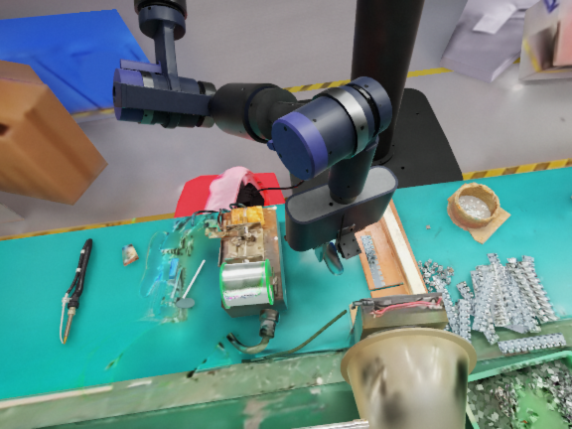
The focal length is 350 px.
The solder wire reel at <254, 278> and the brown box at <10, 143> are 1.61 meters apart.
The photo places the solder wire reel at <254, 278> at a depth of 0.51 meters.
The real-world distance between pixel <403, 171> and pixel <335, 115> is approximately 0.96 meters.
